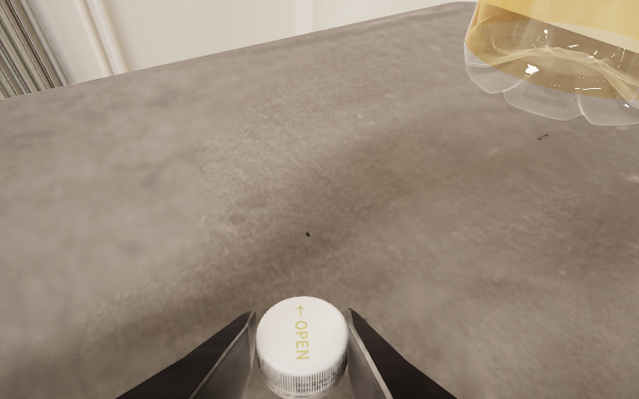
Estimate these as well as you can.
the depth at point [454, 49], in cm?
about 48.6 centimeters
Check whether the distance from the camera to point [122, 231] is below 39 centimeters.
yep
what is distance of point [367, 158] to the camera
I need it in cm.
about 31.7 centimeters
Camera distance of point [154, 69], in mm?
about 443 millimeters
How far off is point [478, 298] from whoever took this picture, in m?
about 0.219 meters
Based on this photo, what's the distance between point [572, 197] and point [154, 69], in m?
about 0.447 meters
